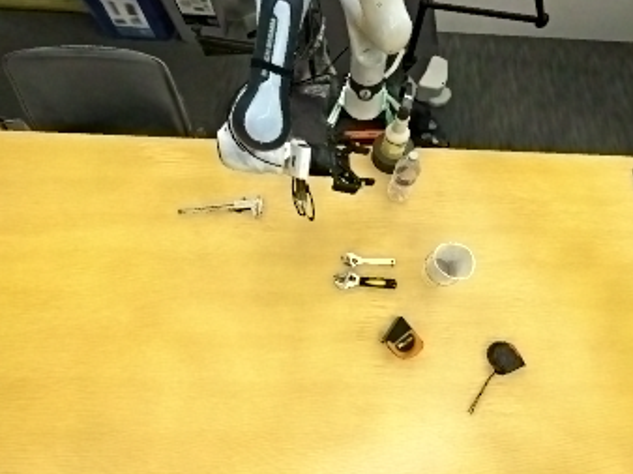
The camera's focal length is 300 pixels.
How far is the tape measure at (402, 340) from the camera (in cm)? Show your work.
Physical size ≈ 8.5 cm
Edges: (389, 327), (415, 354)
Apparent size = sqrt((415 - 389)^2 + (354 - 327)^2) = 37 px
Depth = focal length * physical size / apparent size = 300 * 8.5 / 37 = 68.9 cm
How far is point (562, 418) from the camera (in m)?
0.72
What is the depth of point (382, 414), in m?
0.71
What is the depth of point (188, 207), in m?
0.87
